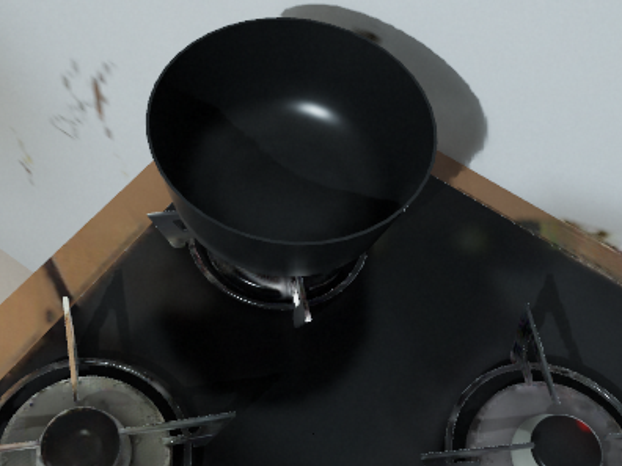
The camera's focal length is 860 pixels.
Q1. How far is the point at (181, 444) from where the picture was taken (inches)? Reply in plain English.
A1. That's 23.3 inches.

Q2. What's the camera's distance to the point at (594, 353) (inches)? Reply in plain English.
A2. About 26.4 inches.

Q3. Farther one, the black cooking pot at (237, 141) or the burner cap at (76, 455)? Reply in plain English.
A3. The black cooking pot.

